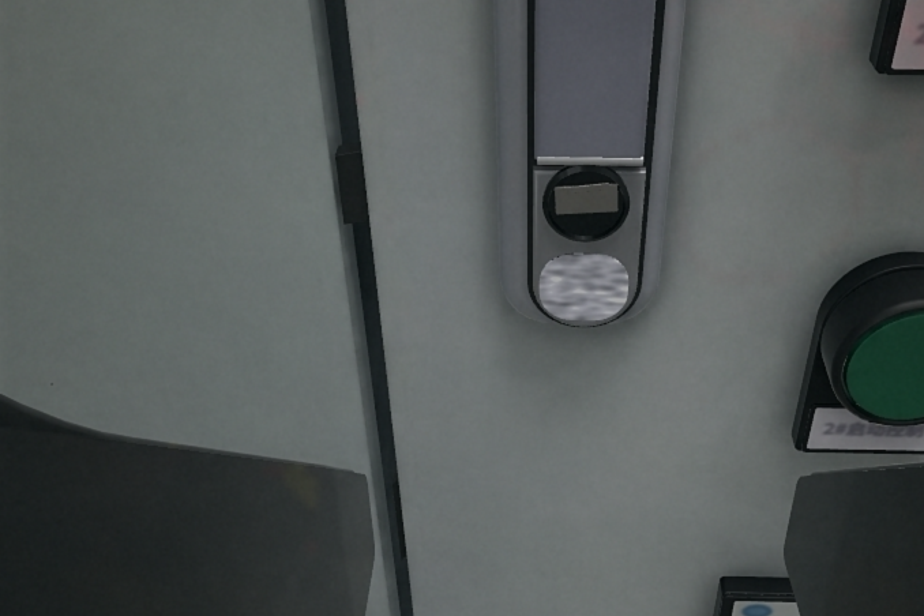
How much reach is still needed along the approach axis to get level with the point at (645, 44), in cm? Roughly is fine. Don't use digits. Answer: seven centimetres
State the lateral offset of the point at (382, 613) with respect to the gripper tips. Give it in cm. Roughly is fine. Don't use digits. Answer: four centimetres to the left
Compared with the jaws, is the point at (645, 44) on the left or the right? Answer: right
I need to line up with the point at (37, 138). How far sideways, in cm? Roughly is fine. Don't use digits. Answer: nine centimetres to the left
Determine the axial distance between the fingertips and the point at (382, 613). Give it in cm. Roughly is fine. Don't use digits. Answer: nine centimetres
